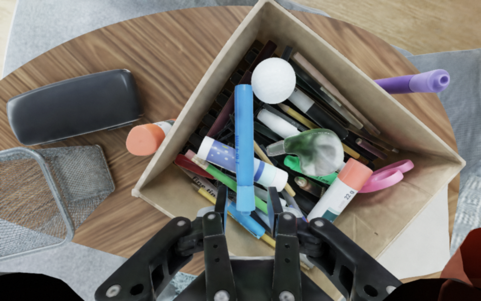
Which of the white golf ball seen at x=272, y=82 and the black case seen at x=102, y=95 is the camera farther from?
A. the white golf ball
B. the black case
B.
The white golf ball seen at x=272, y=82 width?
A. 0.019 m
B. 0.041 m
B.
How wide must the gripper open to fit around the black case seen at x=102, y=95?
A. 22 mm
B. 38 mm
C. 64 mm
C.
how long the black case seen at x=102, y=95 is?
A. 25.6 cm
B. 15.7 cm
B.
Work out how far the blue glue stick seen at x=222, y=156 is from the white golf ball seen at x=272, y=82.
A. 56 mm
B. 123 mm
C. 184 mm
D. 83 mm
D.
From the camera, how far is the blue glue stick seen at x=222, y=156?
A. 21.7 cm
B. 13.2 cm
A.
